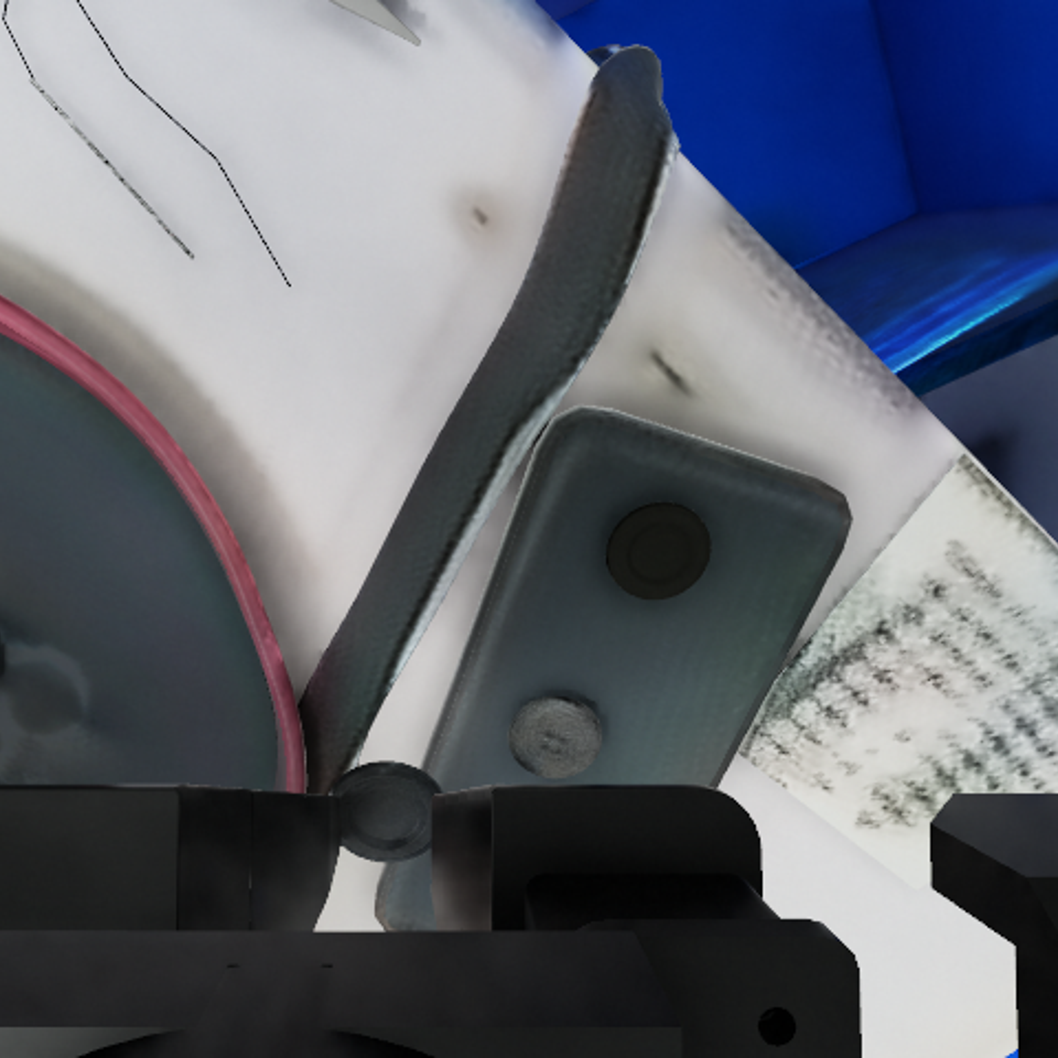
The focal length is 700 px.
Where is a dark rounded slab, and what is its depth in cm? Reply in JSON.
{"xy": [662, 668], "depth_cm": 18.1}
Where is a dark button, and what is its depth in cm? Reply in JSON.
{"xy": [397, 821], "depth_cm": 14.4}
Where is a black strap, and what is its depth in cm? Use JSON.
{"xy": [589, 278], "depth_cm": 15.3}
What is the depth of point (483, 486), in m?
0.17
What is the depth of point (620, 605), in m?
0.17
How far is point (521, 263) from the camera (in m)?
0.16
